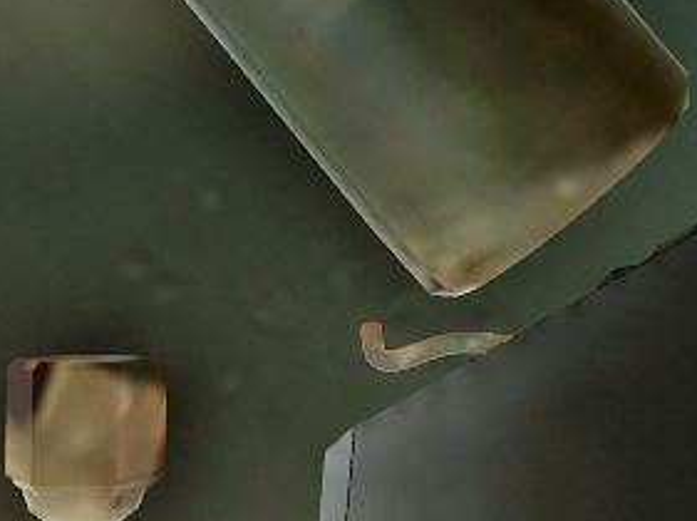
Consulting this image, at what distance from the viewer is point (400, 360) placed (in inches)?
5.46

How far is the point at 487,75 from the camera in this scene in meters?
0.11

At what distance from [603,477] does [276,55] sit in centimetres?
9.6

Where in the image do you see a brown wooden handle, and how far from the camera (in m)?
(504,122), 0.113 m

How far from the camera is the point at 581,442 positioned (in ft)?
0.10

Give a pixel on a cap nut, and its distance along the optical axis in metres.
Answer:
[73,462], 0.126 metres

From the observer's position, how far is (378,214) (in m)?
0.12

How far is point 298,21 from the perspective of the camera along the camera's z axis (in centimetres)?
11.5

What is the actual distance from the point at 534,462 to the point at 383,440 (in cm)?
2.2

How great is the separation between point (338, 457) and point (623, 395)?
46 millimetres

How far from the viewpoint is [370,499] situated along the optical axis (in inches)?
2.29

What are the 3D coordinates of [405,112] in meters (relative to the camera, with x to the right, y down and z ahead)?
(0.005, -0.014, 0.114)

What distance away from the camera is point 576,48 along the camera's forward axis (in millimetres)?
114

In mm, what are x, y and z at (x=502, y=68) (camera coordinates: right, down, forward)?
(15, -18, 113)

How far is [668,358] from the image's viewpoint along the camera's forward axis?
0.03 metres
